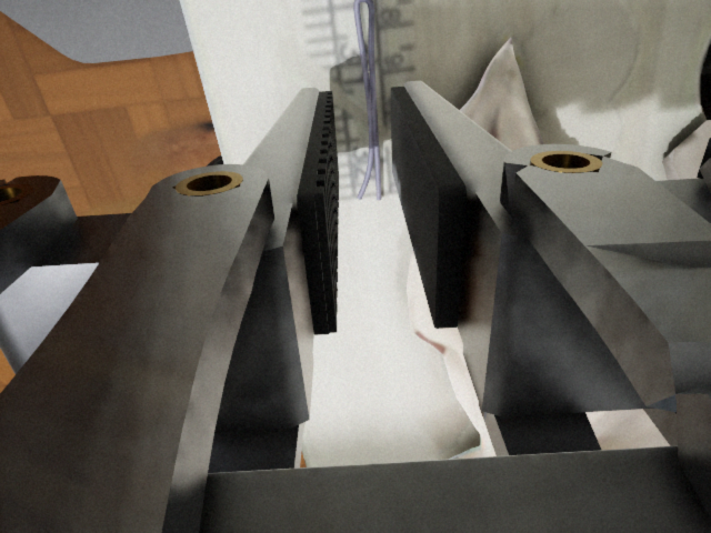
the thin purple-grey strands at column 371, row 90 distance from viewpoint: 11.8 cm
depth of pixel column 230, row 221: 3.5 cm
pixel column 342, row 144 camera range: 12.8 cm
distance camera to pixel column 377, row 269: 14.8 cm
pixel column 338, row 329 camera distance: 16.1 cm
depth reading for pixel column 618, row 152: 13.0 cm
